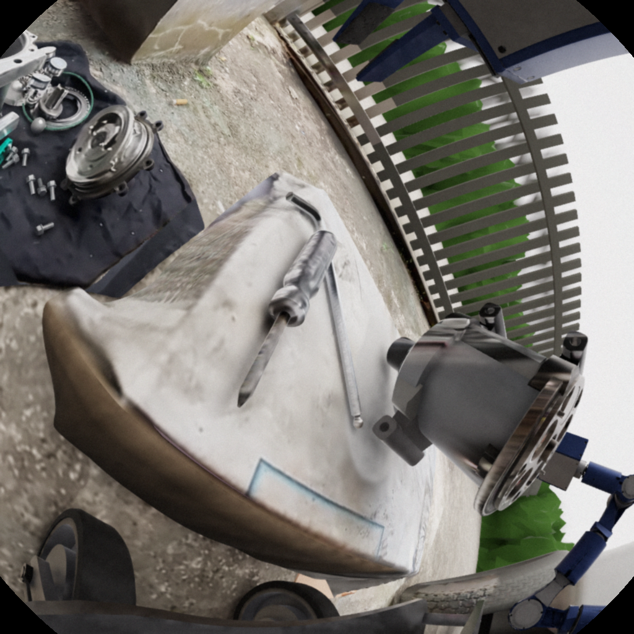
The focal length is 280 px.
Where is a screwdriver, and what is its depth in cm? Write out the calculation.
Location: (306, 288)
Edges: (268, 311), (298, 326)
Apparent span = √((298 − 268)² + (326 − 311)²) = 34 px
Real span ≈ 2.0 cm
Distance from the camera = focal length × real span / apparent span = 280 × 2.0 / 34 = 16.5 cm
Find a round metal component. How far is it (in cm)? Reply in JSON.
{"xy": [83, 101], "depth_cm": 23.7}
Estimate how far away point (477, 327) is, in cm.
21.5
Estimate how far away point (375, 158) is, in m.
1.409
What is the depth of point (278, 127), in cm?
78.1
